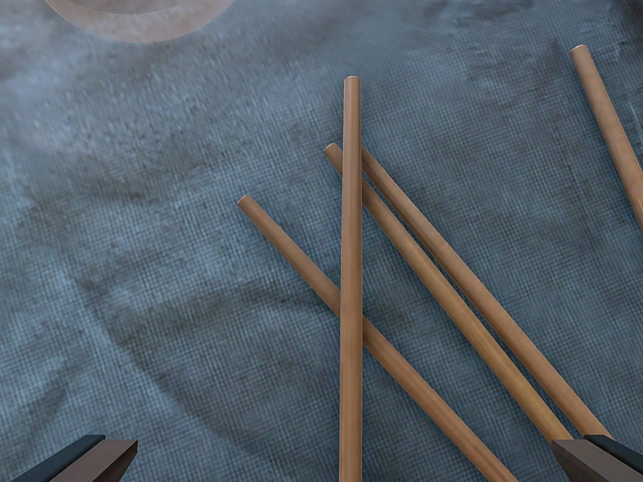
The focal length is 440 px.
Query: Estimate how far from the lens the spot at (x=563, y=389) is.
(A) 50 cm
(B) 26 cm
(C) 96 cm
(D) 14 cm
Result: (D)
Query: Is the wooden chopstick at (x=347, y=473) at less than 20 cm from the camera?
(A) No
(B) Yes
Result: (B)
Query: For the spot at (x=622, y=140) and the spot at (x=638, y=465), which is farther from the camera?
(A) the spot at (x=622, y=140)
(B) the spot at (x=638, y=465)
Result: (A)
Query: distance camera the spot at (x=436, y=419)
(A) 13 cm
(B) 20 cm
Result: (A)
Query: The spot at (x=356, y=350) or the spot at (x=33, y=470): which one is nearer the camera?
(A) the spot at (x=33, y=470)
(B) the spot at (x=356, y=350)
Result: (A)
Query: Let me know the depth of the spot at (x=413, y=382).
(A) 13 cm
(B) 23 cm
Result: (A)
